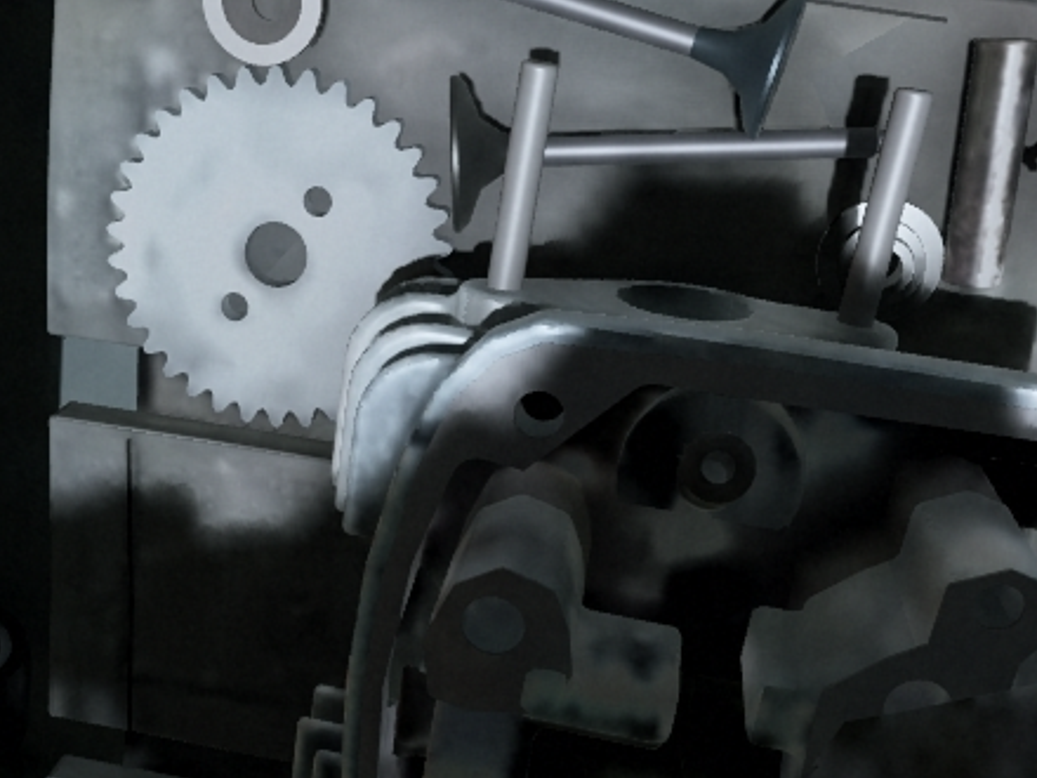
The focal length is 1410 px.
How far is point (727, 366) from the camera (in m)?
0.19
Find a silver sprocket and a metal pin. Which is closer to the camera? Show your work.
Silver sprocket: pixel (366, 248), depth ≈ 26.1 cm
Metal pin: pixel (983, 142), depth ≈ 23.2 cm
Compare the depths: 23.2 < 26.1
Closer to the camera: metal pin
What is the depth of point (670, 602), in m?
0.23
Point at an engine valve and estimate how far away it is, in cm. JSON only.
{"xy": [866, 140], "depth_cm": 23.9}
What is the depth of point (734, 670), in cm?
22.7
